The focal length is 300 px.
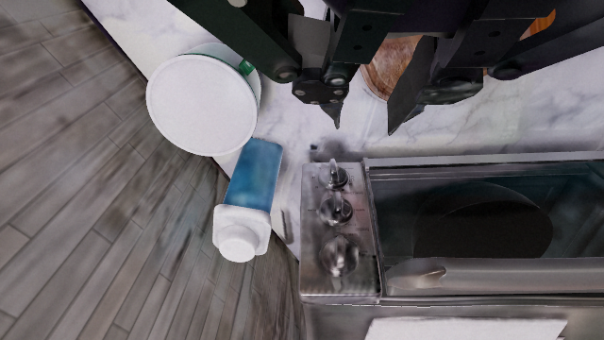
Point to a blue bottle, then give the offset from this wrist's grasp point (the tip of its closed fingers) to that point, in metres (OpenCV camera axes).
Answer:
[241, 205], offset (-0.104, 0.071, 0.128)

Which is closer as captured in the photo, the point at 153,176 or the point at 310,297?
the point at 310,297

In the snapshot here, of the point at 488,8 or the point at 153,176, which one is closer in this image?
the point at 488,8

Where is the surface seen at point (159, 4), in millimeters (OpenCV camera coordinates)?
(-155, -181, 330)

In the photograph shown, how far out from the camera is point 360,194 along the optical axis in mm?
352

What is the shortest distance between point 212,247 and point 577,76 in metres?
0.488

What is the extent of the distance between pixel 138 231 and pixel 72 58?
0.185 meters

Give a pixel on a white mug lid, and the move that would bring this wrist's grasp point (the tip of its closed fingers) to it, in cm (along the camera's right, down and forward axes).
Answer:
(193, 94), offset (-14.6, -4.1, 10.7)

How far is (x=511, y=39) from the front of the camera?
0.075 m

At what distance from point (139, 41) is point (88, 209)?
0.680 ft

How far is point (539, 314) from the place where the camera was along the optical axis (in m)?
0.290

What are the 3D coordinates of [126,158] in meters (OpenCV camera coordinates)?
(-0.182, -0.012, 0.315)

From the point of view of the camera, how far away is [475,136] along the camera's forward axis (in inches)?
16.15

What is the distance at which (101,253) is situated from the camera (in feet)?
0.834

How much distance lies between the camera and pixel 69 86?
286 mm

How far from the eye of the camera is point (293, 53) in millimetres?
103

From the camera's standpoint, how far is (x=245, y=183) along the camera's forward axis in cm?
34.7

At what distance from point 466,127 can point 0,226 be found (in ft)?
1.561

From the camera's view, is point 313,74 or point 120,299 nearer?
point 313,74
